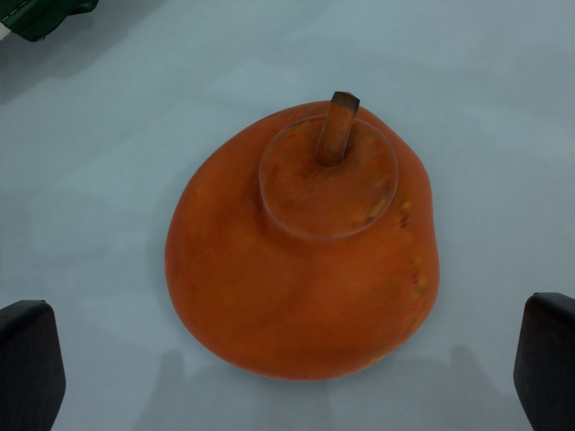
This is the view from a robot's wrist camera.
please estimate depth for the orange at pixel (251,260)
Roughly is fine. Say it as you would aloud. fourteen centimetres
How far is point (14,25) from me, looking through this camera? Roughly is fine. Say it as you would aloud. twenty-one centimetres
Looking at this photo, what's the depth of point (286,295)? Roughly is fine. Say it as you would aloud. fourteen centimetres
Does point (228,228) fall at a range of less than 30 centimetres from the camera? yes
